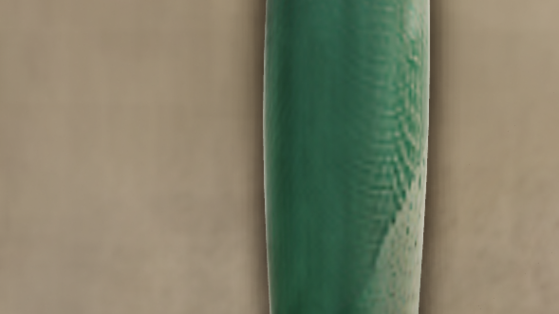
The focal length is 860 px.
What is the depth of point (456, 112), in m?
0.12
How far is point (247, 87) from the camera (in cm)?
12.5
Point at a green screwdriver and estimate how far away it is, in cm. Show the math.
Location: (322, 102)
Edges: (264, 189), (425, 189)
Span in pixels = 425 - 264 = 161 px
Real span: about 2.1 cm
Depth = focal length * real span / span in pixels = 860 * 2.1 / 161 = 11.2 cm
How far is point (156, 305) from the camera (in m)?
0.12
